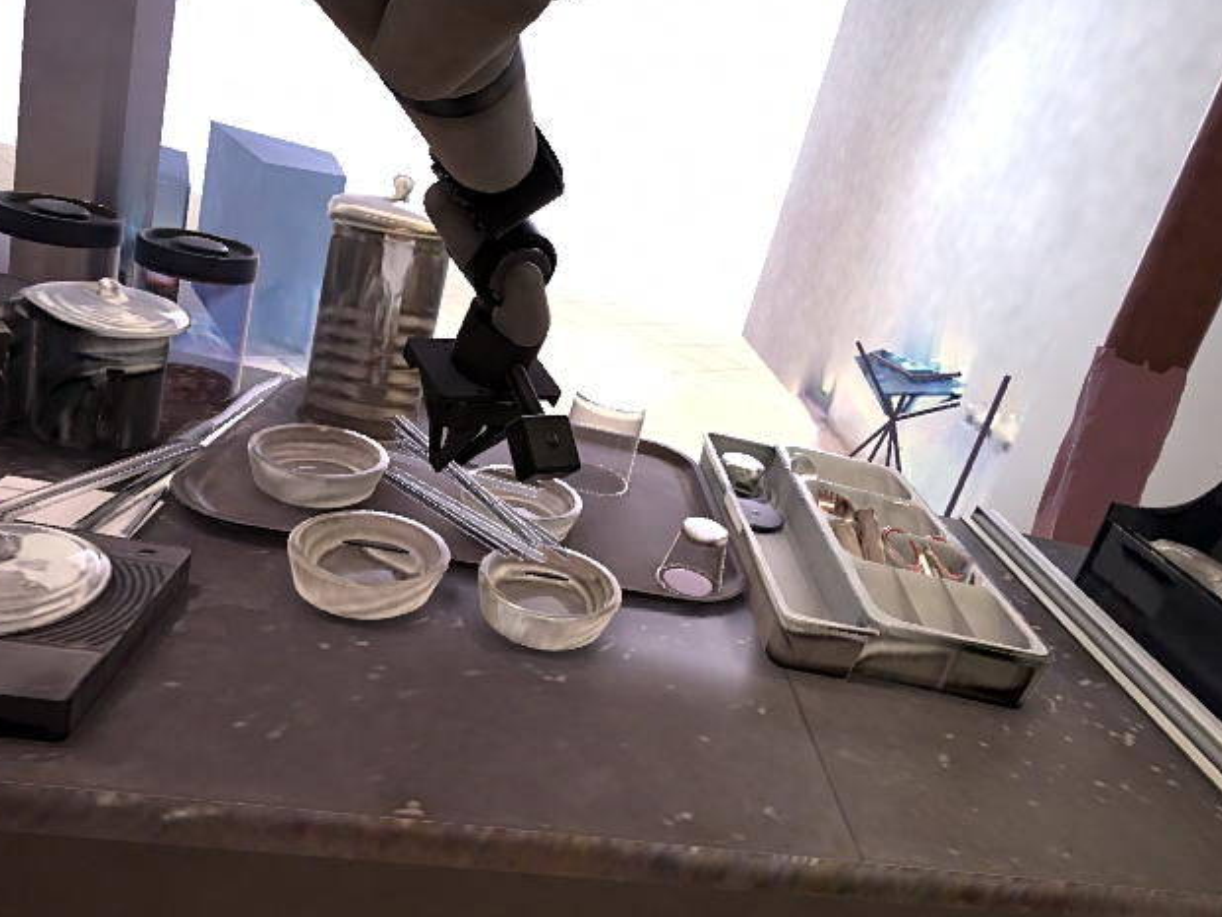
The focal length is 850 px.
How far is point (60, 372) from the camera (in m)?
0.63
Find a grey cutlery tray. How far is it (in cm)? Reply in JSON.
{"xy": [880, 620], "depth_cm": 66.5}
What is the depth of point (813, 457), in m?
1.03
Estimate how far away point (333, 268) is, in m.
0.76
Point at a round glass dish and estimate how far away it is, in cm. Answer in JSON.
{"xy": [520, 597], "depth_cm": 63.1}
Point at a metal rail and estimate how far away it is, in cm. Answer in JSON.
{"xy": [1128, 662], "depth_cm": 82.2}
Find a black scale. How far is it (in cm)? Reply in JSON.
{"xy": [46, 681], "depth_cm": 40.7}
